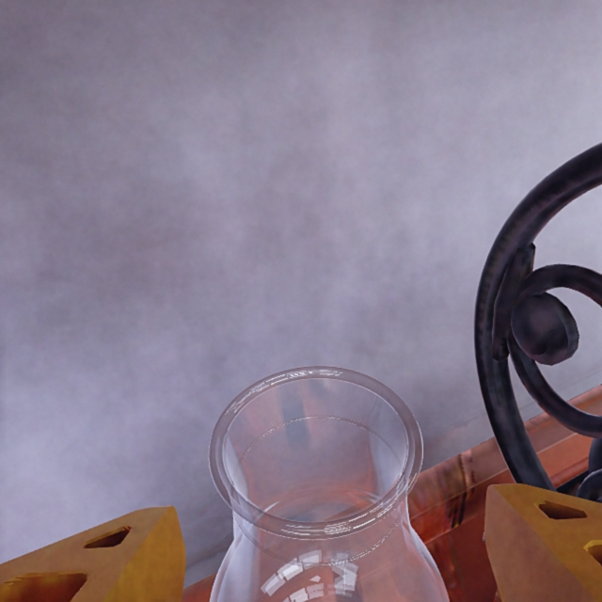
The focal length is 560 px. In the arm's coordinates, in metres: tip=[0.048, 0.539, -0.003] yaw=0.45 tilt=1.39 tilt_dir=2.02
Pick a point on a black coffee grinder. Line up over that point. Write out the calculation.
Black coffee grinder: at (505, 281)
Spot straight below the gripper: below the picture
Offset right in the picture ≈ 0.041 m
Offset up in the picture ≈ 0.043 m
Picture right, in the arm's axes = (cos(yaw), sin(yaw)) = (cos(0.45), sin(0.45)) = (0.900, 0.435)
Picture up, in the arm's axes = (-sin(yaw), cos(yaw)) = (-0.435, 0.900)
Move = offset right × picture right + offset up × picture up = 0.041 × (0.900, 0.435) + 0.043 × (-0.435, 0.900) = (0.018, 0.057) m
Goal = tip + move = (0.048, 0.539) + (0.018, 0.057) = (0.066, 0.596) m
Length of the move = √(0.018² + 0.057²) = 0.060 m
Lined up to begin with (within 0.02 m)? 0.060 ≥ 0.02, so no
